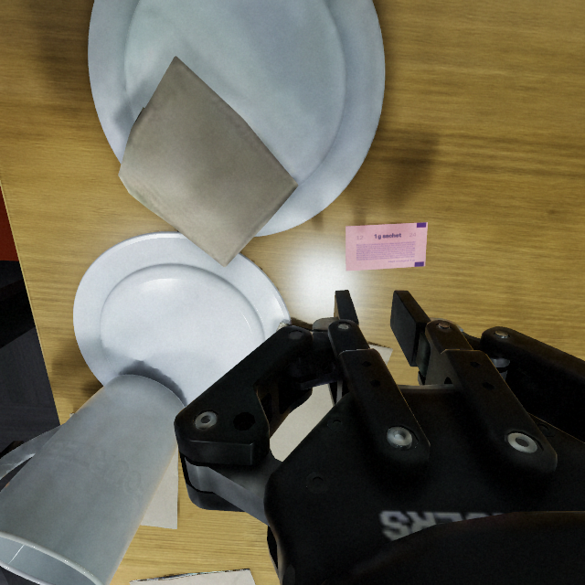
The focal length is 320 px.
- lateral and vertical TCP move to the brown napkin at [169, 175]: 12.7 cm to the left, then 6.0 cm up
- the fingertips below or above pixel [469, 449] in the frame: above
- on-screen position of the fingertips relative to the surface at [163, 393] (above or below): above
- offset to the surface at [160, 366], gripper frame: 15.8 cm to the left, then 9.5 cm down, then 7.1 cm forward
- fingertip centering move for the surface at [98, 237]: 19.4 cm to the left, then 1.4 cm up
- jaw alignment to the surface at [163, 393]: 15.0 cm to the left, then 11.0 cm down
